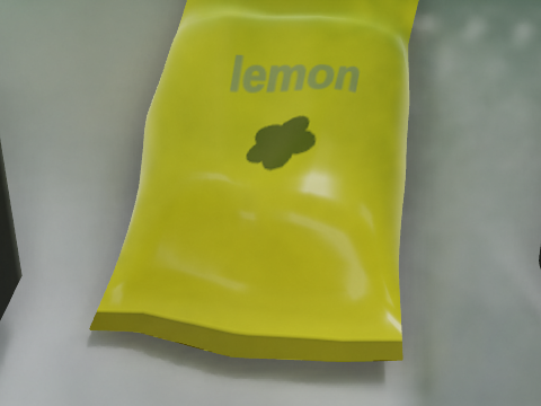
What is the depth value of the small yellow packet at pixel (284, 96)? Round it.
Roughly 11 cm
Using depth, how far is the small yellow packet at pixel (284, 96) from point (308, 236)? Round it.
Roughly 2 cm
What is the distance between the camera and point (308, 236)? Round it.
Roughly 10 cm
What's the camera's distance to point (335, 318)? Round it.
Roughly 10 cm
